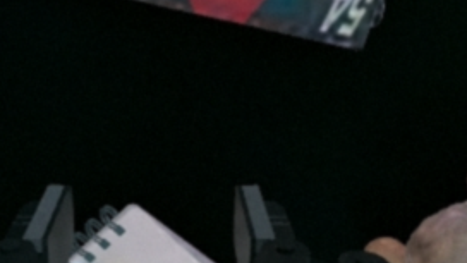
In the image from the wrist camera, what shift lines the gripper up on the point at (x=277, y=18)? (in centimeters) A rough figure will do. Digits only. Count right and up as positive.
(4, 6)
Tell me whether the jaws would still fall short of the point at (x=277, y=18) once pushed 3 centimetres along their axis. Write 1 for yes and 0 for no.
0
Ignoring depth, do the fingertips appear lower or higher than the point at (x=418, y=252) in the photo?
higher
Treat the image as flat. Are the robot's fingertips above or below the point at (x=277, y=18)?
below
